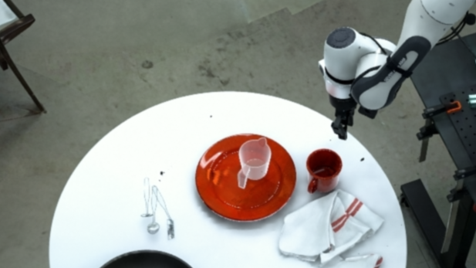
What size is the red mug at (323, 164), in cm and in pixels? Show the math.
Physical size ≈ 11.4 cm
Endpoints: (323, 148), (325, 192)
Size in pixels = √((325 − 323)² + (192 − 148)²) = 44 px
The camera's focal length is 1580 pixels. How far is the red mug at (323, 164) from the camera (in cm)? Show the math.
Distance from the camera = focal length × physical size ÷ size in pixels = 1580 × 11.4 ÷ 44 = 409.4 cm
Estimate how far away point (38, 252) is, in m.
4.85
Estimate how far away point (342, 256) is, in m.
4.00
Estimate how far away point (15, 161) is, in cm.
501.3
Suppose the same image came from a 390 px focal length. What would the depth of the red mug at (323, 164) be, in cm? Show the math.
Distance from the camera = focal length × physical size ÷ size in pixels = 390 × 11.4 ÷ 44 = 101.0 cm
